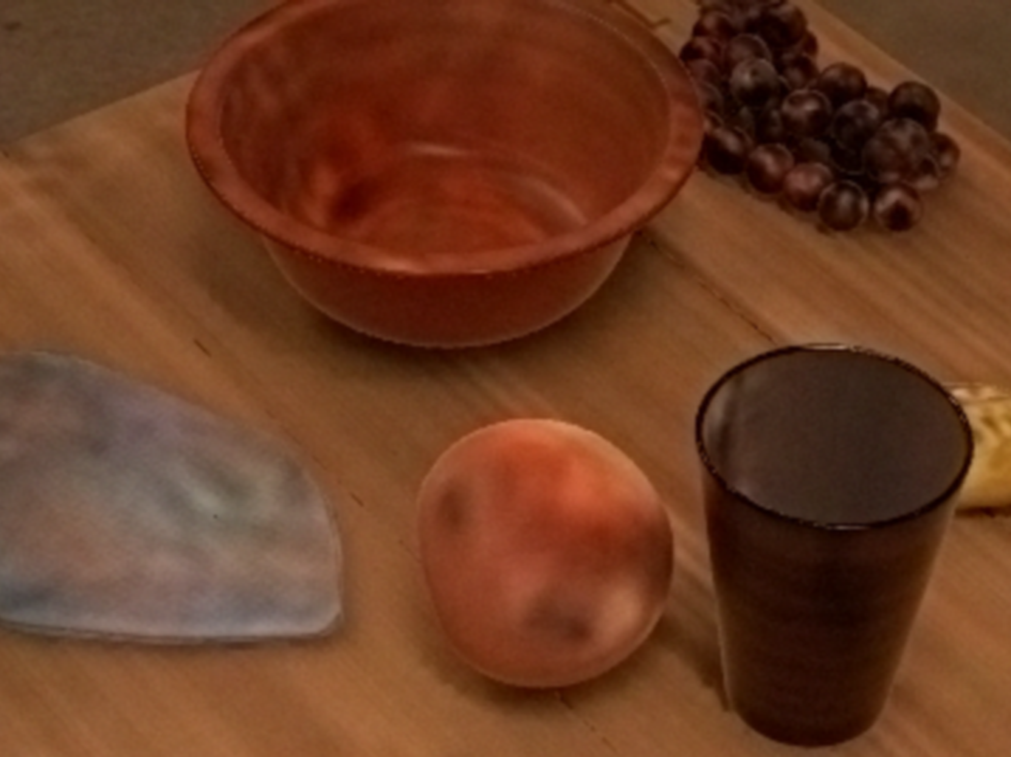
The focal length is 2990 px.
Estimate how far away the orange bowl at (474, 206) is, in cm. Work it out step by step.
Actual size ≈ 15.5 cm
Edges: (197, 173), (692, 173)
Size in the image = 692 − 197 = 495 px
Distance = focal length × actual size ÷ size in the image = 2990 × 15.5 ÷ 495 = 93.6 cm
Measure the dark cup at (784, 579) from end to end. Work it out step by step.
Actual size ≈ 11.1 cm
Edges: (737, 714), (865, 349)
Size in the image = √((865 − 737)² + (714 − 349)²) = 387 px
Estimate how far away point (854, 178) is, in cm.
105.4
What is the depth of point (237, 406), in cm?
95.6
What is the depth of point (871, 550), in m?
0.784
